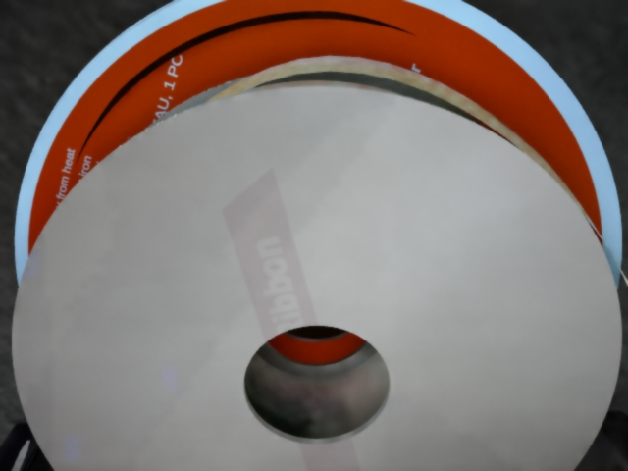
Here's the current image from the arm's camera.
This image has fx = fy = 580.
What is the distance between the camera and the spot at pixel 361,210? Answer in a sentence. The picture puts the spot at pixel 361,210 at a depth of 7.0 centimetres.
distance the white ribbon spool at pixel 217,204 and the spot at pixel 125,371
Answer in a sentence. The direct distance between the white ribbon spool at pixel 217,204 and the spot at pixel 125,371 works out to 2.8 centimetres.
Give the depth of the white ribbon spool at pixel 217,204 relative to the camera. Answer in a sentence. The distance between the lens and the white ribbon spool at pixel 217,204 is 6.9 centimetres.
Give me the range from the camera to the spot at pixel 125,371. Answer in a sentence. From where the picture was taken, the spot at pixel 125,371 is about 7.9 centimetres away.
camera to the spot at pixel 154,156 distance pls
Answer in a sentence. Relative to the camera, the spot at pixel 154,156 sits at a depth of 6.7 centimetres.
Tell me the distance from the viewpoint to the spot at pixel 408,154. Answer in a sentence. From the viewpoint of this photo, the spot at pixel 408,154 is 6.7 centimetres away.
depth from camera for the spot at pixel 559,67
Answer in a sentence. Seen from the camera, the spot at pixel 559,67 lies at a depth of 12.8 centimetres.
